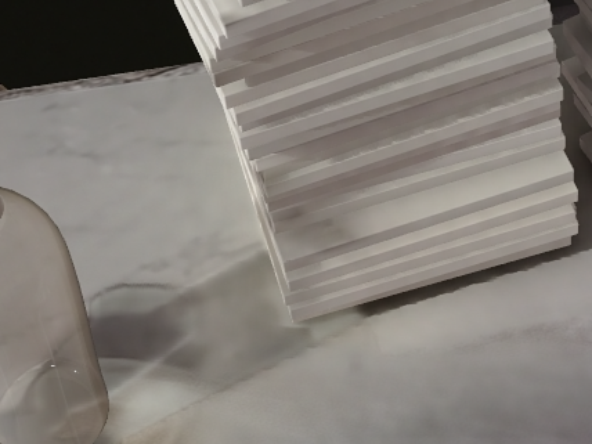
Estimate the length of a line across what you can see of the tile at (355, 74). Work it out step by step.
Physical span ≈ 15.2 cm
Endpoints: (234, 118), (550, 5)
Span in pixels = √((550 − 234)² + (118 − 5)²) = 336 px
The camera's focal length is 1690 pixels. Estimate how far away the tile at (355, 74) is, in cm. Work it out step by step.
Depth = focal length × physical span / span in pixels = 1690 × 15.2 / 336 = 76.5 cm
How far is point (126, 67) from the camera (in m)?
1.734
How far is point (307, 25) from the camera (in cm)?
71.2
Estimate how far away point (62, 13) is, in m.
1.789
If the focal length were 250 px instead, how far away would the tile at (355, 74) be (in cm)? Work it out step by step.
Depth = focal length × physical span / span in pixels = 250 × 15.2 / 336 = 11.3 cm
